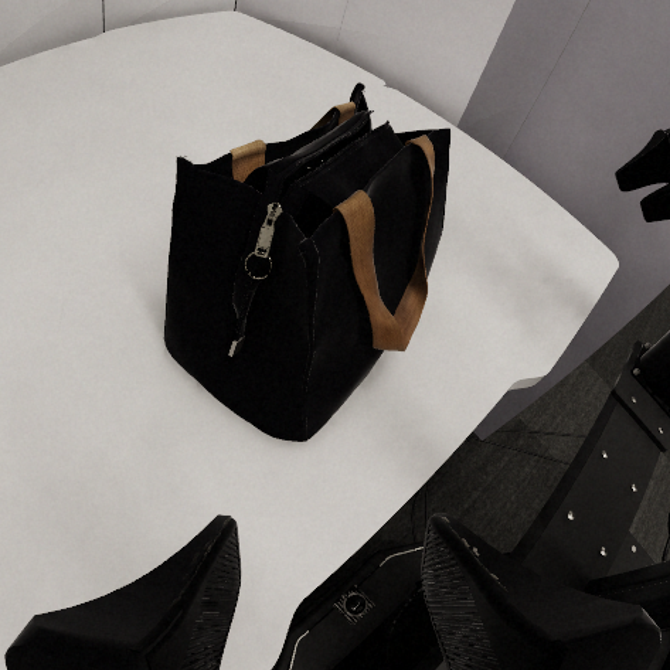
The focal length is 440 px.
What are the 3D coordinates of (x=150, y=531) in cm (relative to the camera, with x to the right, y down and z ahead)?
(-13.8, 14.6, 28.8)

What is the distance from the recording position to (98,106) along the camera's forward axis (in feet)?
1.954

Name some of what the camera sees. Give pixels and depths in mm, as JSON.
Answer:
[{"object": "black bag", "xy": [329, 240], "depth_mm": 244}]

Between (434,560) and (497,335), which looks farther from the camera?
(497,335)

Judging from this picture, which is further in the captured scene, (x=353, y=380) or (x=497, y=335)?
(x=497, y=335)

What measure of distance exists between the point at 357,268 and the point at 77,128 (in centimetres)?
56.9

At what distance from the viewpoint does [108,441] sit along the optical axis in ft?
1.047

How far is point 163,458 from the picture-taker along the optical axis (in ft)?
1.063

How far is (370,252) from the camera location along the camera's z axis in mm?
282

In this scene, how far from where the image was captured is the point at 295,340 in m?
0.289

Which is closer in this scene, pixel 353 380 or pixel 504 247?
pixel 353 380

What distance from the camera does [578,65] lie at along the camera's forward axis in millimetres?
586

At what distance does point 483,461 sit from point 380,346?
3.450 ft

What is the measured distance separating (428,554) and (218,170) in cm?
24.5

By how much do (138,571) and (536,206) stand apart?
2.499 feet

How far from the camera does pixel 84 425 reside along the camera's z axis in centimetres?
32.1

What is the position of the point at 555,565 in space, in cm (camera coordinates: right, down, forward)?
(19.2, 19.4, 31.1)

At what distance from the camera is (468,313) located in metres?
0.494
